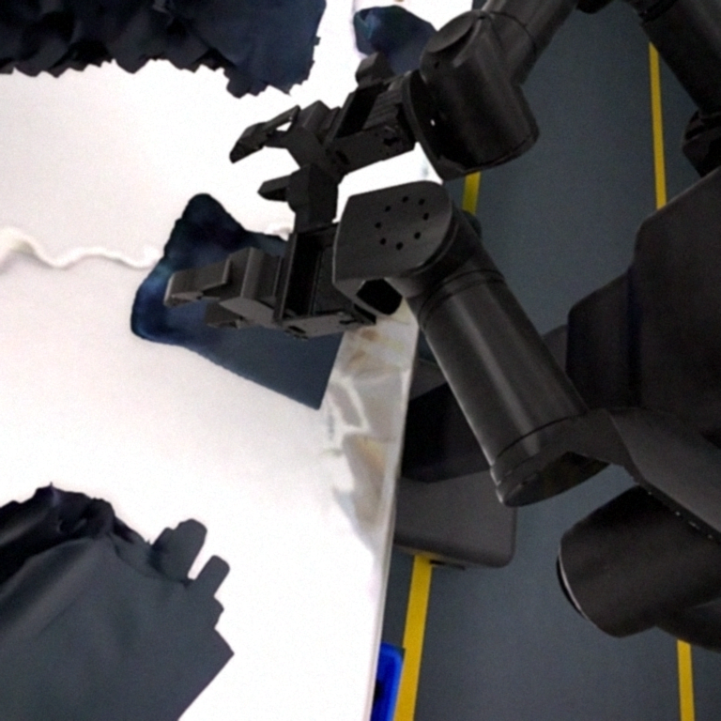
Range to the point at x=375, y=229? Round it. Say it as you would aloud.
forty-two centimetres
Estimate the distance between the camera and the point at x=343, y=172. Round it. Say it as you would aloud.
sixty-three centimetres
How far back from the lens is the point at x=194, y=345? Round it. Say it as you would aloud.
seventy-six centimetres
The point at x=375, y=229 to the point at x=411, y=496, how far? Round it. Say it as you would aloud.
one hundred two centimetres
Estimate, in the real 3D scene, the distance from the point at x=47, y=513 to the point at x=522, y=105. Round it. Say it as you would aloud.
sixty-four centimetres
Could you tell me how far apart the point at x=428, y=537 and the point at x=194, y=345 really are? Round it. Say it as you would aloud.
eighty-one centimetres
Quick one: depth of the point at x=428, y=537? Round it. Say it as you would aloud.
one hundred thirty-four centimetres
